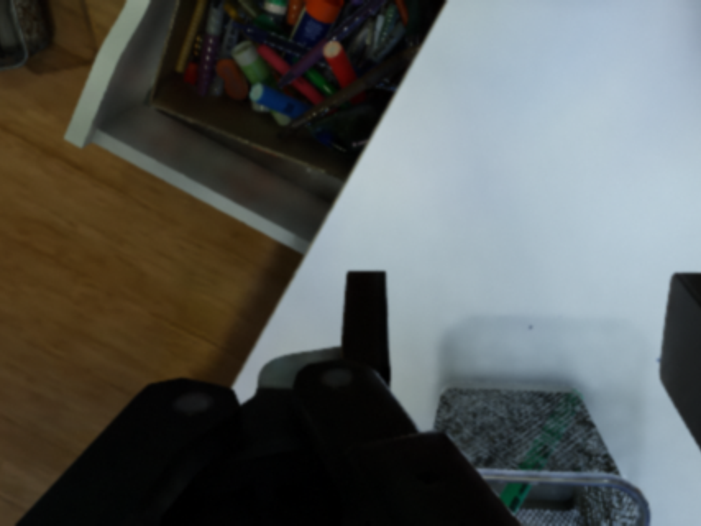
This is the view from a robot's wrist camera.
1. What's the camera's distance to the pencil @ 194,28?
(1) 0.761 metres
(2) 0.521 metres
1
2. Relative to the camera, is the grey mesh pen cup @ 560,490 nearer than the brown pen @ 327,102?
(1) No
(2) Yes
2
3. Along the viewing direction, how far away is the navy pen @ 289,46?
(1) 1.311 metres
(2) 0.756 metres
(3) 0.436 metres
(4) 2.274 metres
2
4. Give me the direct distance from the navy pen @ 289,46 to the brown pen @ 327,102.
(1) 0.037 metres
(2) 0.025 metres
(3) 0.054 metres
3
